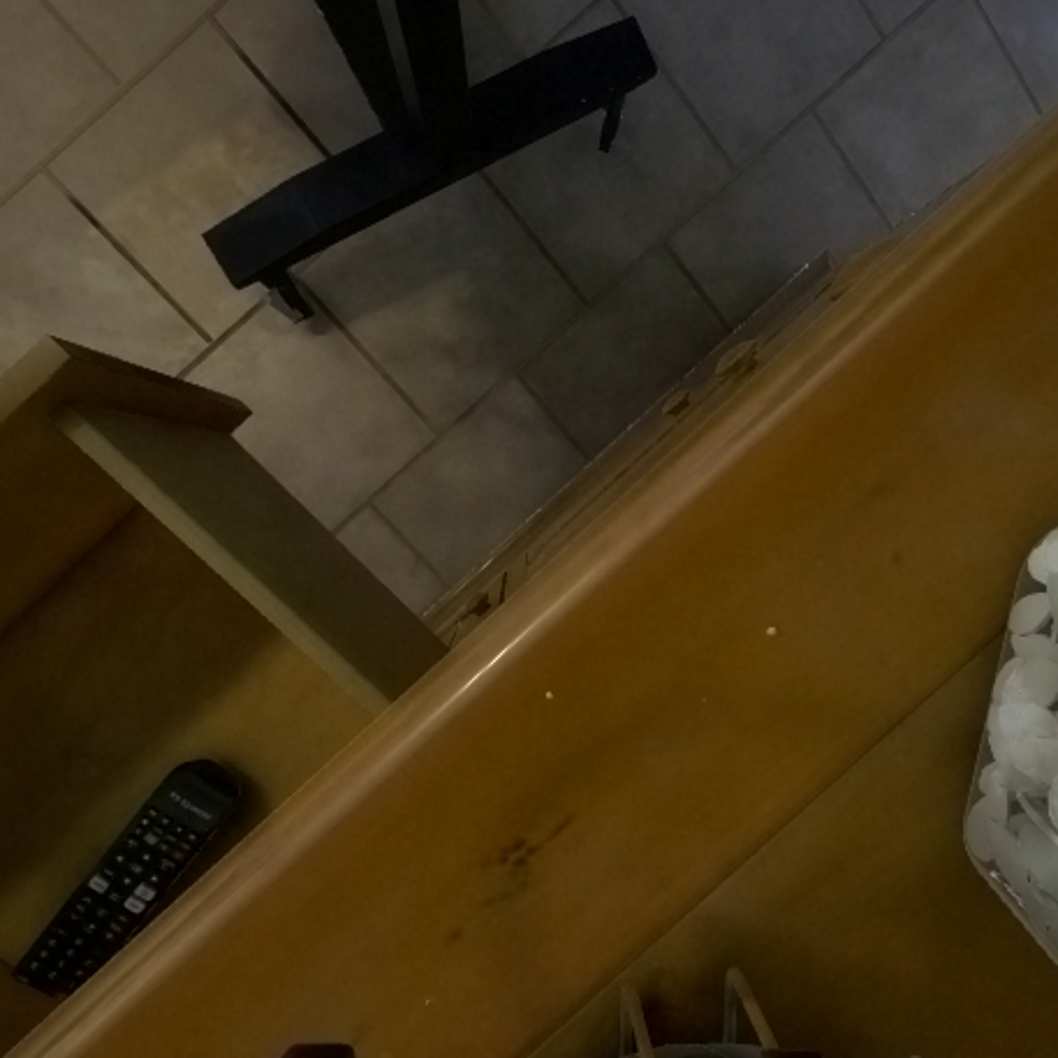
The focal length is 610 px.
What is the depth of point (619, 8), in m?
0.900
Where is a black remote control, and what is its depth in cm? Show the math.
Pixel: (195, 806)
Edges: (38, 990), (221, 766)
Span in the image = √((221 - 38)² + (990 - 766)²) = 289 px
True span ≈ 17.4 cm
Depth = focal length · true span / span in the image = 610 · 17.4 / 289 = 36.7 cm
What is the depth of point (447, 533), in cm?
98.2
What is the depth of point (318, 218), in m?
0.759
